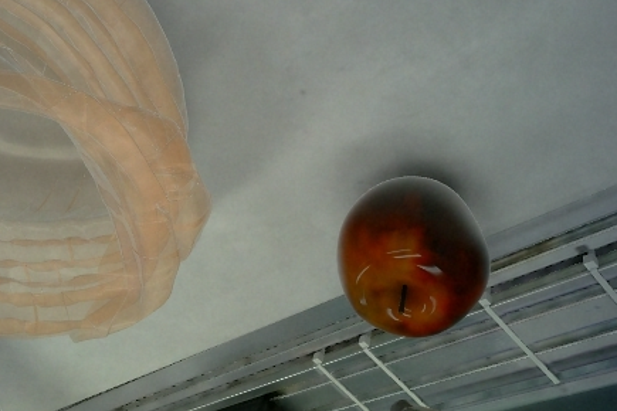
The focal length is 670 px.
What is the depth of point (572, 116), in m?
0.330
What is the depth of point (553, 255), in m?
0.402
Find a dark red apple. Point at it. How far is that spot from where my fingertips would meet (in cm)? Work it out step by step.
Where the fingertips would meet: at (192, 388), depth ≈ 14.0 cm
Dark red apple: at (426, 258), depth ≈ 31.2 cm
Ahead = object depth − fingertip depth = 31.2 − 14.0 = 17.2 cm
Right of the fingertips ≈ 9.6 cm
Down from the fingertips ≈ -0.3 cm
Distance = √(ahead² + right² + down²) = √(17.2² + 9.6² + (-0.3)²) = 19.7 cm
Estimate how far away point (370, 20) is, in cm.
33.4
